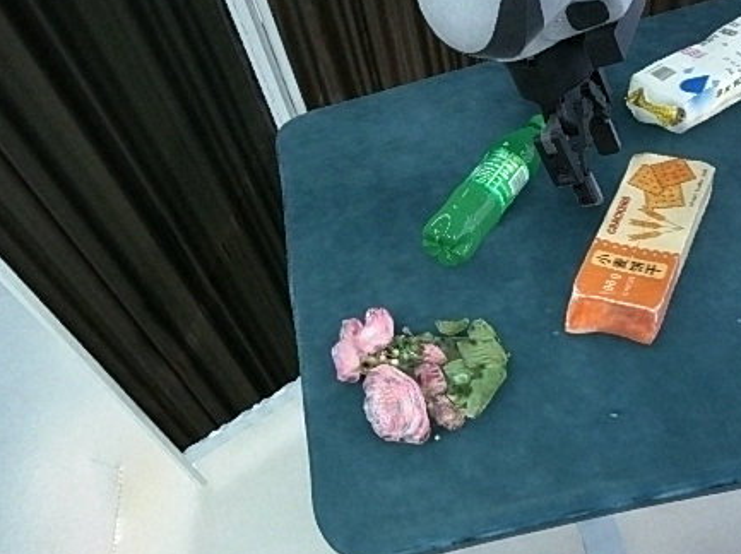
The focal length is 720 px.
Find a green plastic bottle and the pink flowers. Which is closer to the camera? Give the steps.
Green plastic bottle: pixel (452, 238), depth ≈ 79.2 cm
Pink flowers: pixel (408, 404), depth ≈ 66.2 cm
Depths: 66.2 < 79.2
Closer to the camera: pink flowers
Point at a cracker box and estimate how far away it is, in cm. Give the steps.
Location: (625, 245)
Opposite edges: (597, 232), (682, 264)
Apparent span = √((682 − 597)² + (264 − 232)²) = 91 px
Actual span ≈ 9.0 cm
Depth = focal length × actual span / apparent span = 720 × 9.0 / 91 = 71.2 cm
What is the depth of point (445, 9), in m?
0.467
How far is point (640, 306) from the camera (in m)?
0.690
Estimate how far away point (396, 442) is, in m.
0.699
